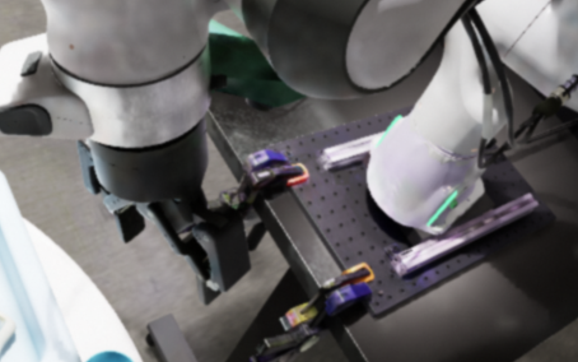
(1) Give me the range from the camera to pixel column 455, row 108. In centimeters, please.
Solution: roughly 82.7 cm
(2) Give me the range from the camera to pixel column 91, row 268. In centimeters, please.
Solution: roughly 194.0 cm
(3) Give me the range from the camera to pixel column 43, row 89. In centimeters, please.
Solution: roughly 37.1 cm
